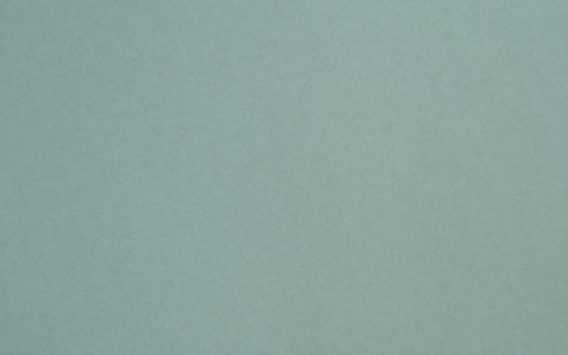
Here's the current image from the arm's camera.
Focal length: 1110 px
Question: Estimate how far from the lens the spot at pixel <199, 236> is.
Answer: about 8.3 in

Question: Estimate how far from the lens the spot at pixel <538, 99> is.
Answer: about 9.1 in

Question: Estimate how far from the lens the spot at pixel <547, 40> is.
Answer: about 9.5 in

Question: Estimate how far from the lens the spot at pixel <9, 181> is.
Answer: about 8.7 in

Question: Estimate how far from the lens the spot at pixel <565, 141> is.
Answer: about 8.8 in

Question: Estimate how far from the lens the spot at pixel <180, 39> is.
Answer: about 9.6 in

